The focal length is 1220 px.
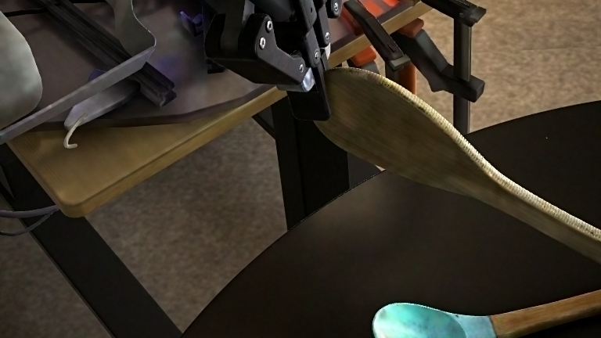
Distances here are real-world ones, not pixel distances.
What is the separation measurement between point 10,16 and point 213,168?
85.6cm

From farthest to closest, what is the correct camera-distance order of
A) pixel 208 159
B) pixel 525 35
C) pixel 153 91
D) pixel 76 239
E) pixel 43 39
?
pixel 525 35
pixel 208 159
pixel 76 239
pixel 43 39
pixel 153 91

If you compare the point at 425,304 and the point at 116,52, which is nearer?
the point at 425,304

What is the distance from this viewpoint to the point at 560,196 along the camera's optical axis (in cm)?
102.8

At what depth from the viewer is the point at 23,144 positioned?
3.753ft

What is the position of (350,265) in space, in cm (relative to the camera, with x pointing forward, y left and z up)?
(99.9, -4.1, -7.9)

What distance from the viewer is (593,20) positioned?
2232 millimetres

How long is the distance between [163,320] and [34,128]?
68.3 cm

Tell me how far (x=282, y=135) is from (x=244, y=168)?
0.670m

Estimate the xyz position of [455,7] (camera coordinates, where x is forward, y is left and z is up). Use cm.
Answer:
(117.5, -15.0, 15.6)

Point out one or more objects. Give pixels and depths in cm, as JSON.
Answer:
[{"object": "wooden spoon", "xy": [359, 119], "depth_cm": 64.3}]

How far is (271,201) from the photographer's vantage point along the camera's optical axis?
2015 millimetres

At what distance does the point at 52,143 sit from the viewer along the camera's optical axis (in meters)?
1.142

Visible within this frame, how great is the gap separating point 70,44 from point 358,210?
362mm

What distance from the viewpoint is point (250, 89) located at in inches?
45.27

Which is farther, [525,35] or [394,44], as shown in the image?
[525,35]

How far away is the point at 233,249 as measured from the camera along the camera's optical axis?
6.422 ft

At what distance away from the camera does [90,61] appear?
119.0cm
